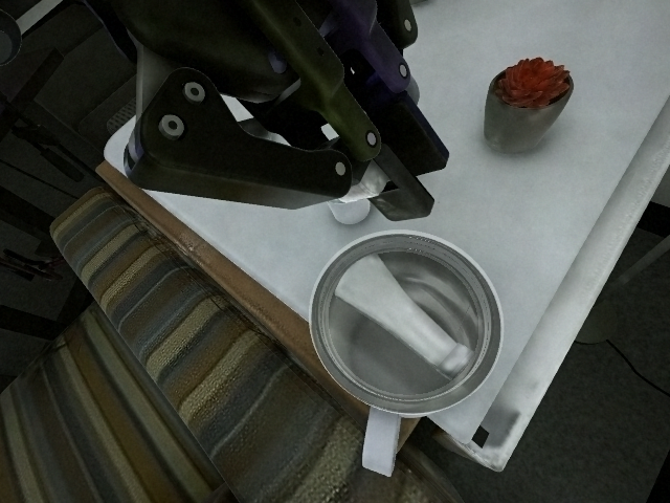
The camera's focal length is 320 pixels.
How much farther pixel column 618, row 177 is than pixel column 348, row 181 from the camera: 7.4 inches.
Depth-wise, pixel column 626, row 378 exceeds pixel column 258, row 266 by 18.7 inches.
Pixel column 81, row 226 lies at roughly 19.1 inches from the camera.
Between pixel column 626, row 378 and pixel column 258, row 266, the distance is 36.2 inches.
From the camera's viewpoint, the farther of pixel column 626, row 484 and pixel column 523, row 42 is pixel column 626, row 484.
Measured point to point, pixel column 626, row 484 and pixel column 523, row 42 are 34.2 inches apart.
